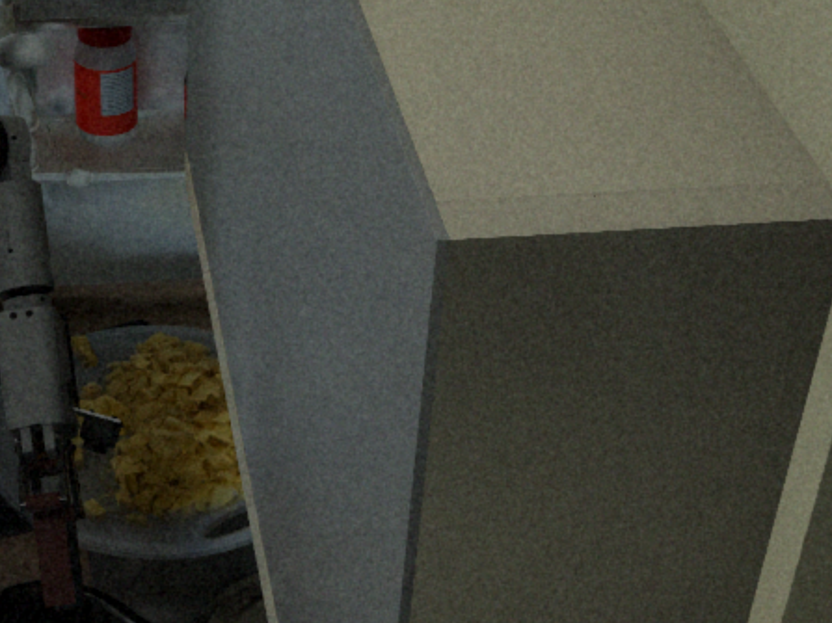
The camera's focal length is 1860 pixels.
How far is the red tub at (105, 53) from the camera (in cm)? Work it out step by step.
Real size: about 6.0 cm
Opposite edges: (74, 85), (137, 85)
Apparent size = 137 - 74 = 63 px
Depth = focal length * real size / apparent size = 1860 * 6.0 / 63 = 177.1 cm
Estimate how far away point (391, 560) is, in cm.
53.4
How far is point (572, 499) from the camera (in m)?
0.507
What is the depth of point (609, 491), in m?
0.507
